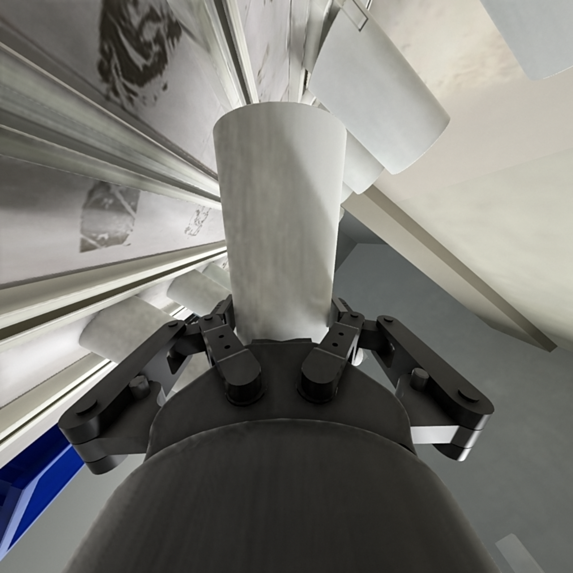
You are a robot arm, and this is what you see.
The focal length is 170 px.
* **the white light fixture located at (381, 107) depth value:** 197 mm
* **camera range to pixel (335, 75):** 191 mm
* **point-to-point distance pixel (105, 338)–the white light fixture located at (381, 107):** 406 mm
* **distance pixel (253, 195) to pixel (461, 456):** 129 mm
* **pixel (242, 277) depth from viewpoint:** 100 mm
